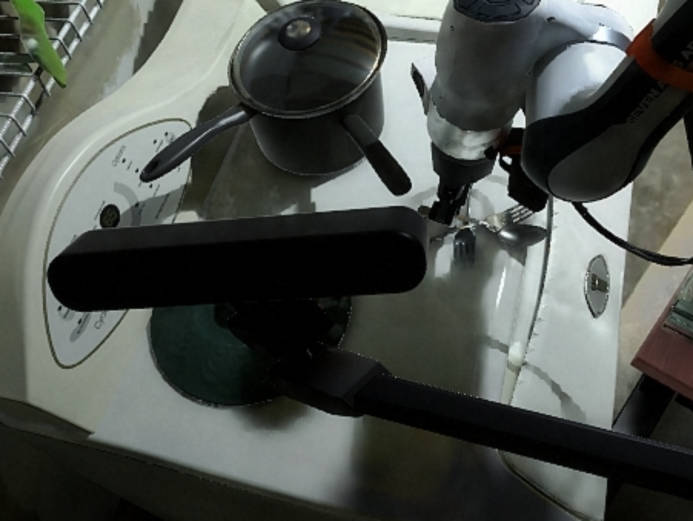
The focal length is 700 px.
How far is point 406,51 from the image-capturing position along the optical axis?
1042 millimetres

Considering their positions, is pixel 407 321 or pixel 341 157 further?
pixel 341 157

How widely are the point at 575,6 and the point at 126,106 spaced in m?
0.573

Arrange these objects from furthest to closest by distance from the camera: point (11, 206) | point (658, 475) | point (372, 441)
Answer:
point (11, 206) > point (372, 441) > point (658, 475)

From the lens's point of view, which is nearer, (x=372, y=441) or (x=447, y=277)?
(x=372, y=441)

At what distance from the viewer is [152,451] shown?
2.556 feet

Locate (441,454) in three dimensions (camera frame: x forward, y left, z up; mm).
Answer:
(723, -99, -198)

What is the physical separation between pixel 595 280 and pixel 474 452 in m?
0.279

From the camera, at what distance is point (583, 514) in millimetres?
733

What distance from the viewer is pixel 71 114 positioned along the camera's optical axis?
4.020ft

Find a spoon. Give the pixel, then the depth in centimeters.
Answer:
(523,232), 83.7 centimeters

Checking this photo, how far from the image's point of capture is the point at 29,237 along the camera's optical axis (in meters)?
0.771

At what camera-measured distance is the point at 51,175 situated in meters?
0.799

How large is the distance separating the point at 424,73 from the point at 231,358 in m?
0.376

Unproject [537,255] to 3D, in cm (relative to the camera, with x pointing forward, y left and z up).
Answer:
(85.8, -23.6, 0.6)

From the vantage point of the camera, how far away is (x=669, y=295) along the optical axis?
5.717 ft

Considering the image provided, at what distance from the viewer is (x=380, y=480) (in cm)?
72.1

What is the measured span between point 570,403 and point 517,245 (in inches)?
7.52
